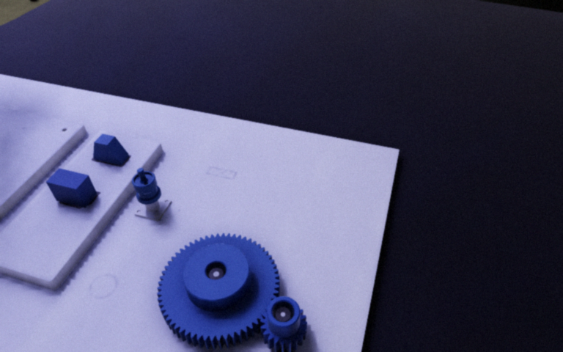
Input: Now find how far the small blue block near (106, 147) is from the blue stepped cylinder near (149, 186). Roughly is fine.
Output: 2 inches
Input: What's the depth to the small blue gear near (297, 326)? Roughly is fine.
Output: 8 inches
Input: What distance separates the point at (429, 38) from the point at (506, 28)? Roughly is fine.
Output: 3 inches
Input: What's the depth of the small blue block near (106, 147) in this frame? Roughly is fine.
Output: 11 inches
